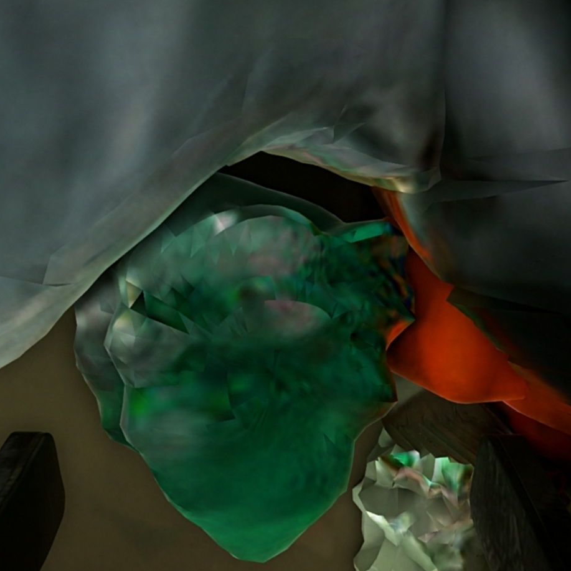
<question>Tell me the distance between the spot at (235,261) and the green toy at (277,324). Reply in plain English.</question>
<answer>Roughly 14 mm in a straight line.</answer>
<question>Tell me the distance between the spot at (124,358) and the spot at (484,487). Reply in plain English.</question>
<answer>Roughly 72 mm in a straight line.</answer>
<question>Tell me the distance between the spot at (8,452) and the spot at (226,184). Reply in plain English.</question>
<answer>Roughly 64 mm in a straight line.</answer>
